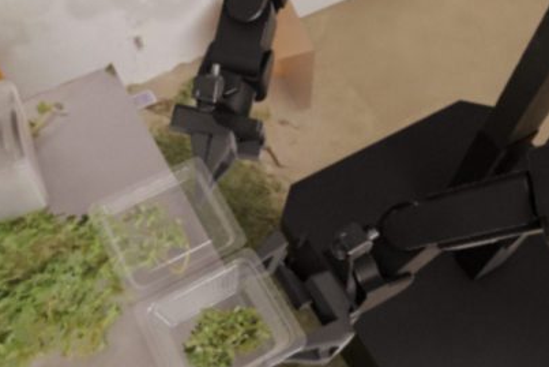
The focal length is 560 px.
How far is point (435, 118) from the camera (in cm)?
135.1
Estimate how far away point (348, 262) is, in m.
0.55
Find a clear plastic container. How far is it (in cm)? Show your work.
Location: (153, 240)
Edges: (107, 256), (223, 197)
Size in the image = √((223 - 107)² + (256 - 197)²) = 130 px
Actual size ≈ 13.0 cm
Distance = focal length · actual size / size in the image = 560 · 13.0 / 130 = 56.0 cm
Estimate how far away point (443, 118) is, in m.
1.35
